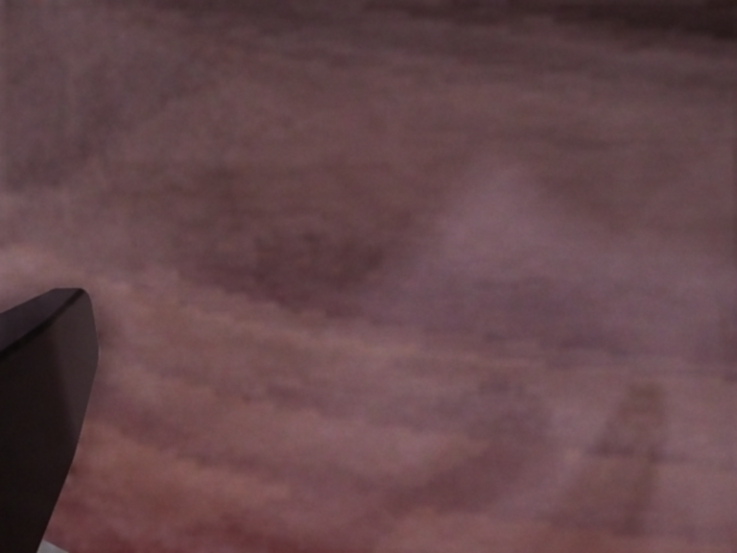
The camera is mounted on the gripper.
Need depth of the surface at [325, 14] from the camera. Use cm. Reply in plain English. 14.1 centimeters or so.
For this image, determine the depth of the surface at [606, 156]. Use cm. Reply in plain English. Looks like 13.9 centimeters.
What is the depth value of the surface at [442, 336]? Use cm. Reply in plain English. The depth is 13.6 centimeters.
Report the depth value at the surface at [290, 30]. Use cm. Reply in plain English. I'd estimate 14.0 centimeters.
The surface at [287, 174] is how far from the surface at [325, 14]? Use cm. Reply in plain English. About 2.7 centimeters, straight-line.
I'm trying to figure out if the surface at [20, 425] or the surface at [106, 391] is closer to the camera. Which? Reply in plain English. It's the surface at [20, 425].
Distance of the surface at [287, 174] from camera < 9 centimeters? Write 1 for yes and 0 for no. 0
